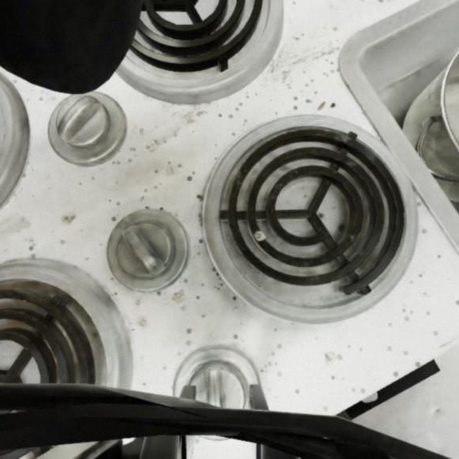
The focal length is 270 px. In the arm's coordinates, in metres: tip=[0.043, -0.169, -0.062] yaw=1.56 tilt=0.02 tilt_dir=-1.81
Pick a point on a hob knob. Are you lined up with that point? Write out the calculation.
Hob knob: at (153, 245)
Spot straight below the gripper: (224, 388)
Gap right in the picture: about -0.044 m
Gap up in the picture: about 0.082 m
Picture right, in the arm's axes = (cos(yaw), sin(yaw)) = (cos(1.56), sin(1.56)) = (0.011, 1.000)
Picture up, in the arm's axes = (-sin(yaw), cos(yaw)) = (-1.000, 0.011)
Move = gap right * picture right + gap up * picture up = -0.044 * (0.011, 1.000) + 0.082 * (-1.000, 0.011) = (-0.082, -0.043) m
Target = tip + move = (0.043, -0.169) + (-0.082, -0.043) = (-0.039, -0.212) m
Length of the move = sqrt((-0.082)^2 + (-0.043)^2) = 0.093 m
Lined up (within 0.02 m)? 0.093 >= 0.02, so no
